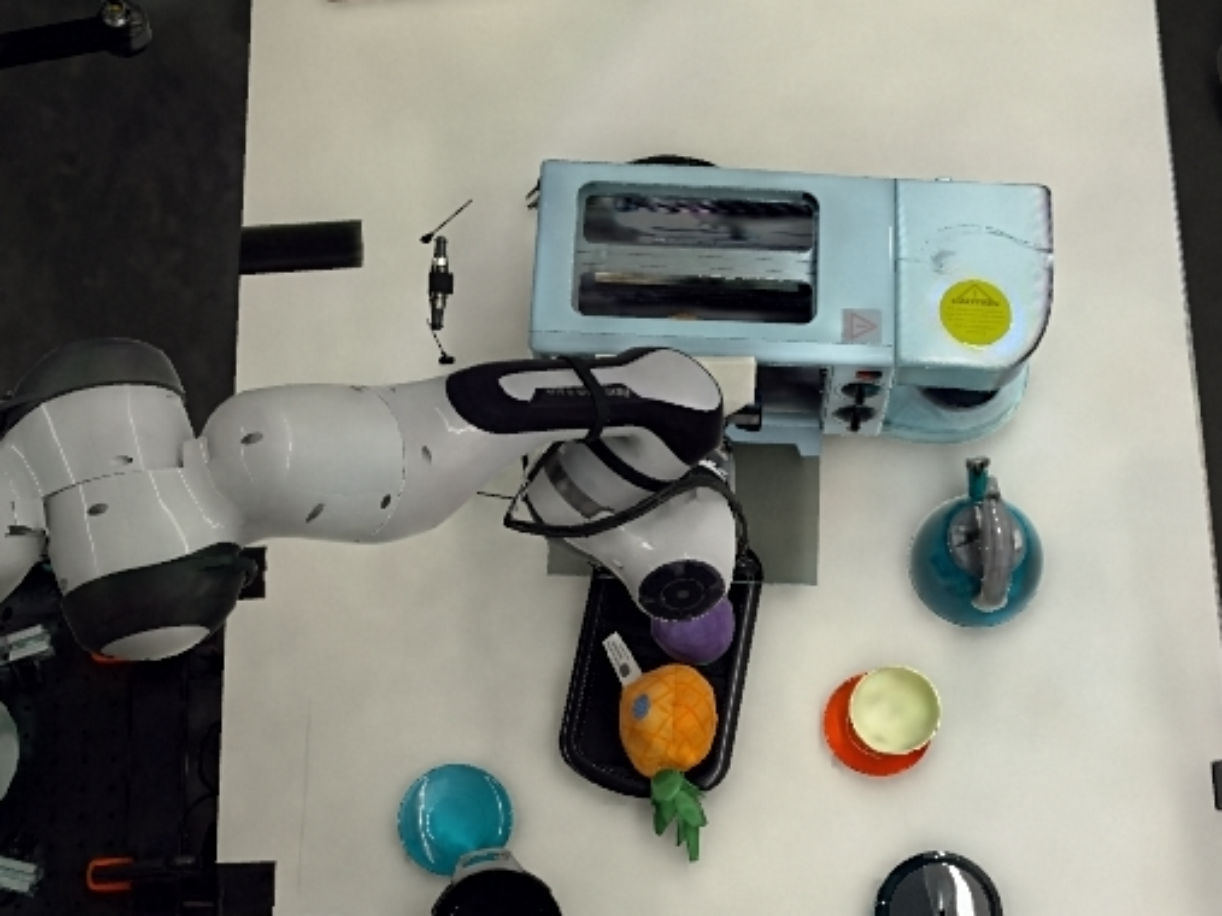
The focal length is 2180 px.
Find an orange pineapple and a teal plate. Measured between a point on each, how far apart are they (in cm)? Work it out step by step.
Orange pineapple: at (656, 714), depth ≈ 188.5 cm
Teal plate: at (435, 806), depth ≈ 192.4 cm
Offset across the image ≈ 21.6 cm
Depth offset = 192.4 - 188.5 = 3.9 cm
Distance = √(offset across the image² + depth offset²) = √(21.6² + 3.9²) = 21.9 cm
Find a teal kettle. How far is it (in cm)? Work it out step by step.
Location: (1015, 594)
Opposite edges: (937, 615), (1016, 506)
Apparent size = √((1016 - 937)² + (615 - 506)²) = 135 px
Physical size ≈ 12.4 cm
Depth = focal length · physical size / apparent size = 2180 · 12.4 / 135 = 200.2 cm
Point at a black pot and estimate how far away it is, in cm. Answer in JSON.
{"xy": [507, 907], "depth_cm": 189.4}
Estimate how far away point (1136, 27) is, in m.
2.248
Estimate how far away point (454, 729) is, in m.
1.951
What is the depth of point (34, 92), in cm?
294.9
